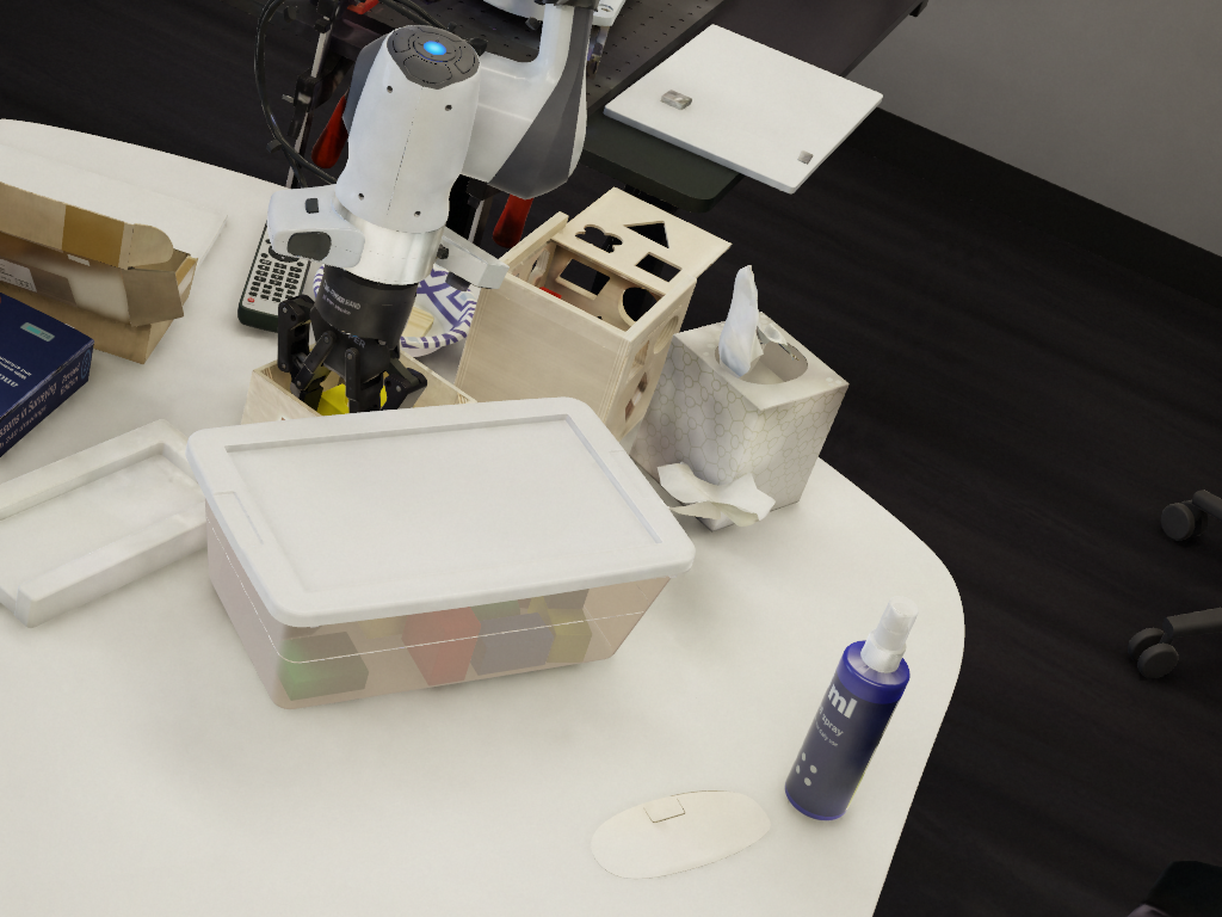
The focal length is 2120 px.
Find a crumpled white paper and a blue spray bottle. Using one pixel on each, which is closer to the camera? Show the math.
Crumpled white paper: pixel (677, 484), depth ≈ 174.2 cm
Blue spray bottle: pixel (843, 736), depth ≈ 149.9 cm
Comparison: 149.9 < 174.2
Answer: blue spray bottle
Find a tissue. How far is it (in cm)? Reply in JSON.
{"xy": [736, 327], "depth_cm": 174.1}
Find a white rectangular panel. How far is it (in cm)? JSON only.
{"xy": [729, 86], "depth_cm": 214.6}
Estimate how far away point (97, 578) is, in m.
1.516
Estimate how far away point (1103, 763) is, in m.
2.909
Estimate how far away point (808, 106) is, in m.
2.157
